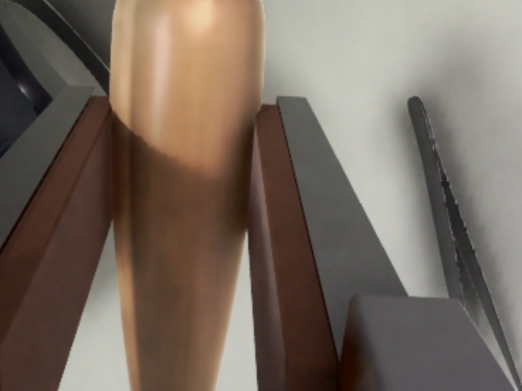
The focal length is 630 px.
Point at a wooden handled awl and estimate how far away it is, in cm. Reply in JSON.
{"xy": [178, 227], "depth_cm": 7.2}
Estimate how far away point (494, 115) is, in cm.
18.3
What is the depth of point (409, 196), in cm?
18.7
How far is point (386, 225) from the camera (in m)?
0.19
